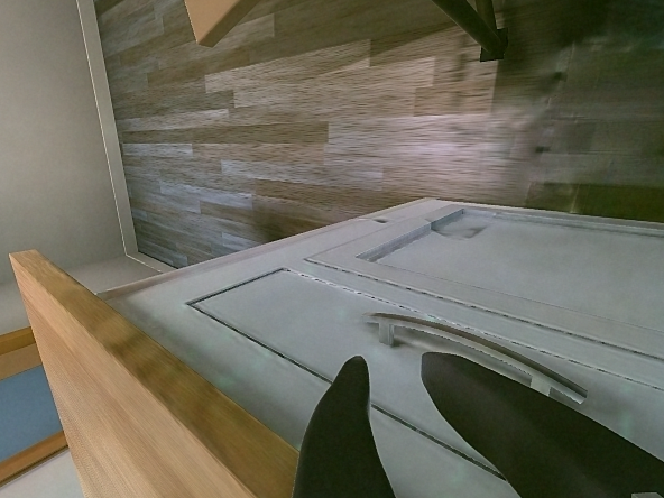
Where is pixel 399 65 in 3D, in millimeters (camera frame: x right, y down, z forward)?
(197, -535, 954)

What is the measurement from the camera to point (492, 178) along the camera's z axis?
34.29 inches

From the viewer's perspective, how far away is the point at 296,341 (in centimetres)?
24.9

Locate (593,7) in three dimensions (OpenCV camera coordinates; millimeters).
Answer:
(543, -501, 685)

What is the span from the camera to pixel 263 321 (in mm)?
278

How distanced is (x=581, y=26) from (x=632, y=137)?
0.260 meters

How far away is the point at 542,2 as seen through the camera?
733mm

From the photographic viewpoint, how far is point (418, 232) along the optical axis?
604mm

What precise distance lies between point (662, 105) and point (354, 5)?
82.0 cm

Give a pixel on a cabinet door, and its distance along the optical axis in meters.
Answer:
(496, 264), 0.453 meters

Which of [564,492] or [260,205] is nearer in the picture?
[564,492]

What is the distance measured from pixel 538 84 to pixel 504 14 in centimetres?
18.9

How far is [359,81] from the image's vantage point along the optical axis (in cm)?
104.3

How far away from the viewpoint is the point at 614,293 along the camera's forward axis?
36.3 cm

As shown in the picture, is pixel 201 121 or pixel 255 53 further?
pixel 201 121

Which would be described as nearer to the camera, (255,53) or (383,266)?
(383,266)

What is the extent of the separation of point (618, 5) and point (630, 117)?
22.1 cm

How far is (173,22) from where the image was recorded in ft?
5.145
